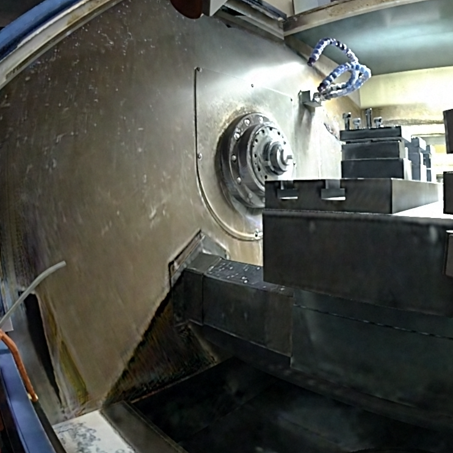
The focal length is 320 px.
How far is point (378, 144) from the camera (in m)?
0.405
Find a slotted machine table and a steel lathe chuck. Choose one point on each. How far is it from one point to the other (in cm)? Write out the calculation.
Slotted machine table: pixel (419, 193), depth: about 31.0 cm
Steel lathe chuck: pixel (257, 159), depth: about 59.4 cm
Offset in the image plane: about 17.9 cm
Depth offset = 59.4 - 31.0 = 28.4 cm
Total distance = sqrt(offset in the image plane^2 + depth offset^2) = sqrt(17.9^2 + 28.4^2) = 33.6 cm
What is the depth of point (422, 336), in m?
0.278
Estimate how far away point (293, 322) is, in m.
0.395
